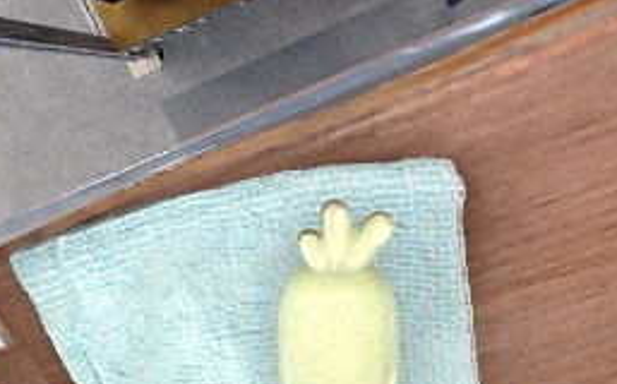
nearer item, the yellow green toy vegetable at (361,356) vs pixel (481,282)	yellow green toy vegetable at (361,356)
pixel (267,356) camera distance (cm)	12
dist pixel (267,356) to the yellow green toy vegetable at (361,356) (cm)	5
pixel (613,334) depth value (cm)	11
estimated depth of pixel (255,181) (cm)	11
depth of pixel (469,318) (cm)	11
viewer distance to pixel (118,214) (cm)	12
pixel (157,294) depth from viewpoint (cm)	11
